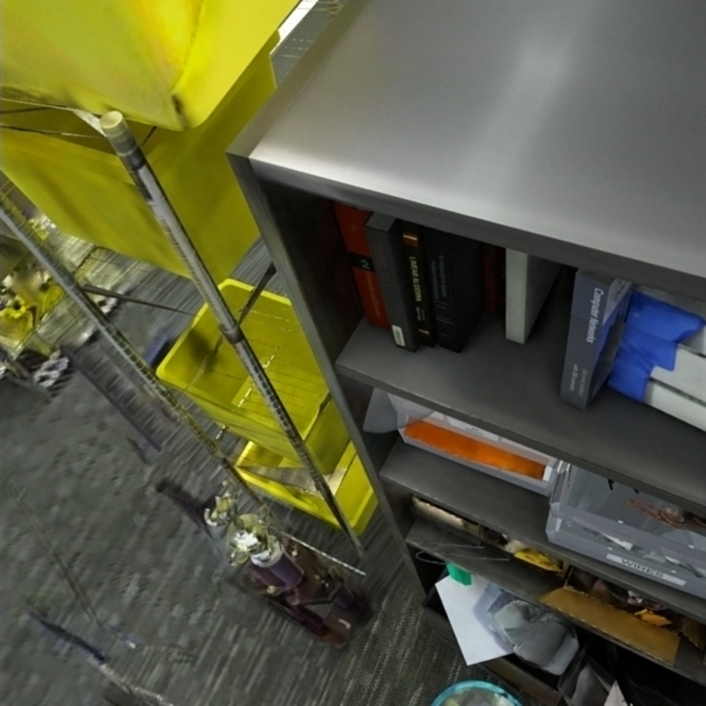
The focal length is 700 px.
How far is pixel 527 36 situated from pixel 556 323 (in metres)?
0.375

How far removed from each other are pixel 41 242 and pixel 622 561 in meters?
1.007

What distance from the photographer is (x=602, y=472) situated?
2.617 ft

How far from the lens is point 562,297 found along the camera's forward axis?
3.007 feet

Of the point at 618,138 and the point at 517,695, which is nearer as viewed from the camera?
the point at 618,138

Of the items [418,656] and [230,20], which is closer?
[230,20]

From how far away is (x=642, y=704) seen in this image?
172.8 centimetres

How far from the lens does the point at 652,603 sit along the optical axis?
125.4 cm

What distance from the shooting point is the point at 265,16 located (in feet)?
2.442

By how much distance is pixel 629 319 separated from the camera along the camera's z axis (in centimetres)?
72.5

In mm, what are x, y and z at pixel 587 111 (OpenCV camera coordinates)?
(193, -200, 575)

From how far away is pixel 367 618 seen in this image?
2161 millimetres

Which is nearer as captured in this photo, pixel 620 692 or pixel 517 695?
pixel 620 692

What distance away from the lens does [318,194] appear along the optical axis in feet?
2.021

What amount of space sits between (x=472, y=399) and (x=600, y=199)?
1.253 ft

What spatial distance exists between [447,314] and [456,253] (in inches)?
4.11

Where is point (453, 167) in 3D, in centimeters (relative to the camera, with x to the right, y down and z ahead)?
(8.2, -15.1, 56.9)
